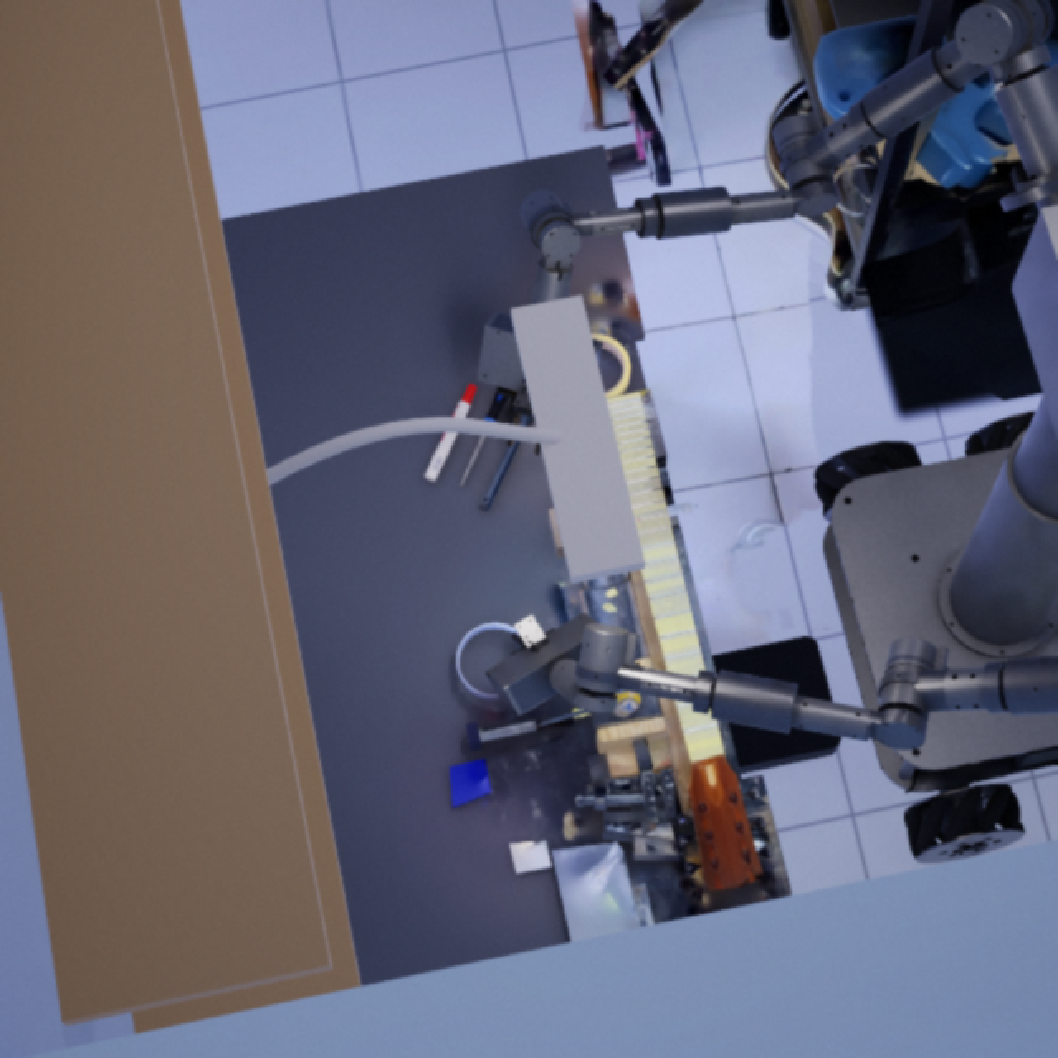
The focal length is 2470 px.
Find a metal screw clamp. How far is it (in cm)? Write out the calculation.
Position in the image: (635, 791)
Opposite edges: (624, 777), (627, 841)
Size in the image = √((627 − 624)² + (841 − 777)²) = 64 px
True size ≈ 8.1 cm
Depth = focal length × true size / size in the image = 2470 × 8.1 / 64 = 312.6 cm
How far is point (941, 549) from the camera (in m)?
3.88
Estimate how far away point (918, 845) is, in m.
3.88
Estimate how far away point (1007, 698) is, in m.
2.83
